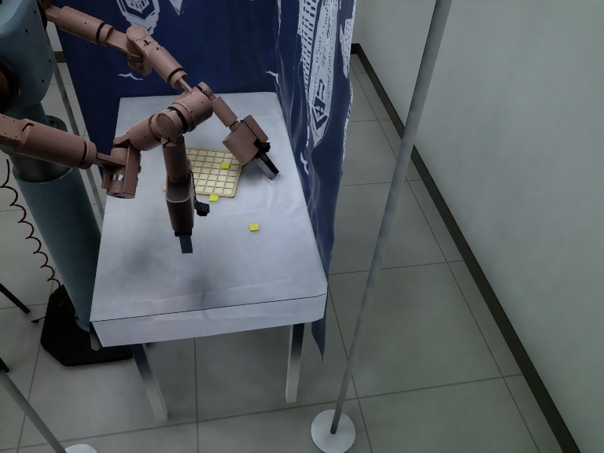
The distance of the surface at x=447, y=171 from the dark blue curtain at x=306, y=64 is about 1.55 m.
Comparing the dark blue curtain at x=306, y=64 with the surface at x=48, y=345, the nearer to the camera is the dark blue curtain at x=306, y=64.
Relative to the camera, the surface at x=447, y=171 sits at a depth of 2.51 m.
